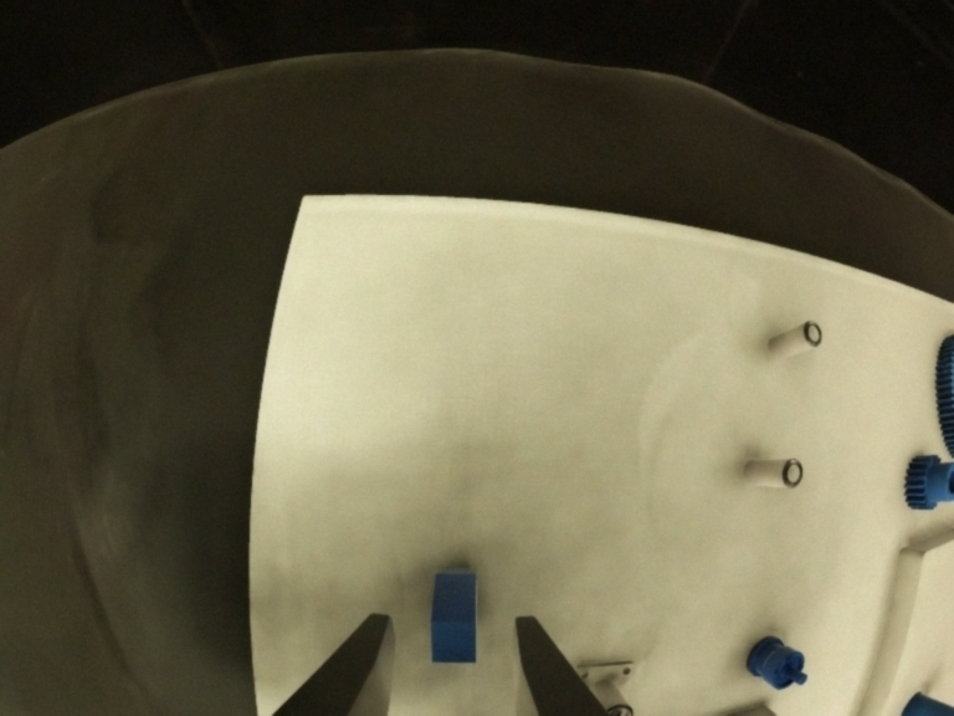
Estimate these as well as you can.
> What 3D move, in the hand's own frame, puts the fingertips on the spot at pixel (495, 695)?
10 millimetres to the right, 38 millimetres down, 6 millimetres forward
> What 3D move, in the hand's own frame, puts the fingertips on the small blue gear @ (929, 477)?
177 millimetres to the right, 8 millimetres up, 17 millimetres forward
> What 3D move, in the hand's own frame, puts the fingertips on the spot at pixel (1, 373)?
228 millimetres to the left, 39 millimetres up, 48 millimetres forward
> What 3D move, in the hand's own frame, puts the fingertips on the spot at pixel (206, 479)?
78 millimetres to the left, 12 millimetres up, 36 millimetres forward
